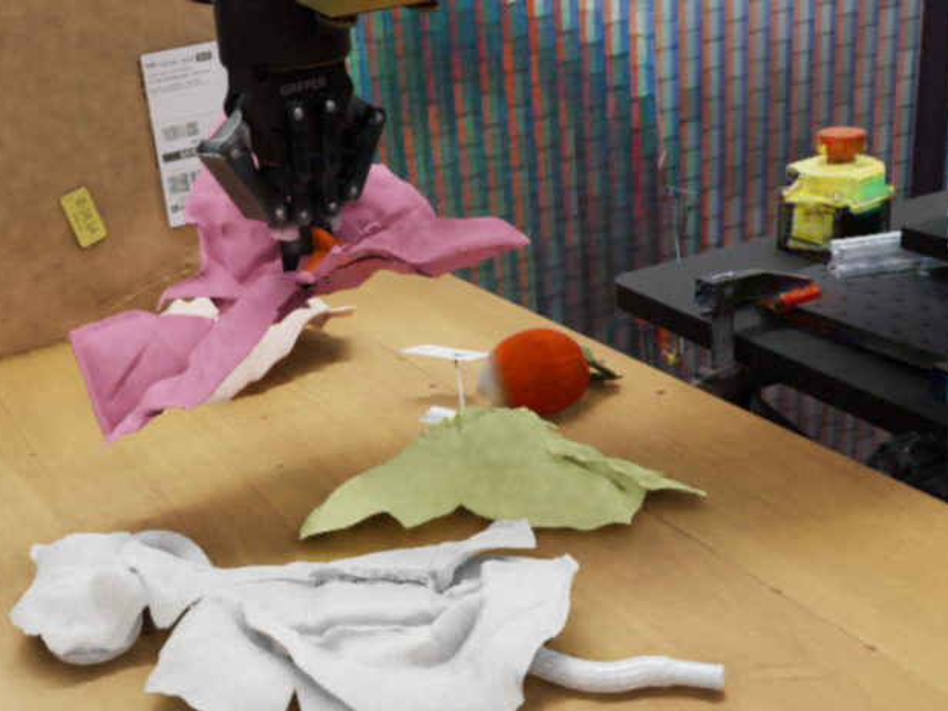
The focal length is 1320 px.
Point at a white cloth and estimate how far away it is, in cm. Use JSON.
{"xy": [411, 644], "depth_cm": 62.6}
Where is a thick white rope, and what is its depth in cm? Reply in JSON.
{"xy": [581, 671], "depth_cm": 62.2}
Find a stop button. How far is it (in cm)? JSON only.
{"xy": [836, 201], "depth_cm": 106.3}
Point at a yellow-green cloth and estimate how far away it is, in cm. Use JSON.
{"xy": [467, 466], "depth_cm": 80.6}
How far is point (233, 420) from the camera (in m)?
0.99
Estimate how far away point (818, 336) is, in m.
0.95
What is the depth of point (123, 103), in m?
1.16
